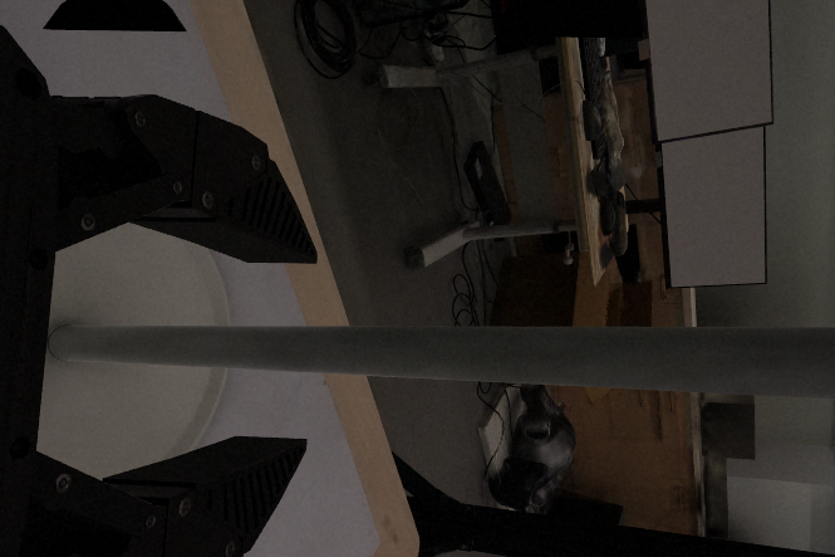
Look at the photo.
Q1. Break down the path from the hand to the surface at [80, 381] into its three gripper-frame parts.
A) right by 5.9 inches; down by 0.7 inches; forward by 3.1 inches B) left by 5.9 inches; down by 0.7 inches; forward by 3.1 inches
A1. B

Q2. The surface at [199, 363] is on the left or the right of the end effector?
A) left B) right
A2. A

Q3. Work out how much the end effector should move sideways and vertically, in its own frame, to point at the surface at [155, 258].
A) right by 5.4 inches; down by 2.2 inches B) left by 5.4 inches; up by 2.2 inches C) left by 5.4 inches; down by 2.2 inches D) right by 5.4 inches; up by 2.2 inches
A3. B

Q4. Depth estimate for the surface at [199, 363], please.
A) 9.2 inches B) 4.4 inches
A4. A

